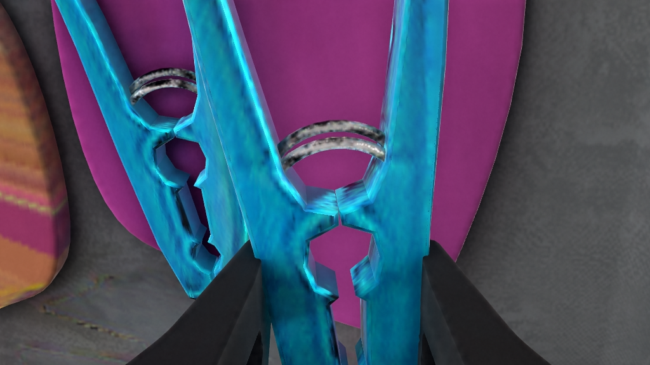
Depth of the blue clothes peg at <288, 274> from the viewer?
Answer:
~10.4 cm
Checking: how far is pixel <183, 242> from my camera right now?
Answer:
~16.4 cm
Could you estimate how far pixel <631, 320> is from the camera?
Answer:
~18.0 cm
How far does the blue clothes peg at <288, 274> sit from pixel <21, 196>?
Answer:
~9.5 cm
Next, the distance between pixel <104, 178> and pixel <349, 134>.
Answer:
~5.9 cm
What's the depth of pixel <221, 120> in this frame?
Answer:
~9.6 cm
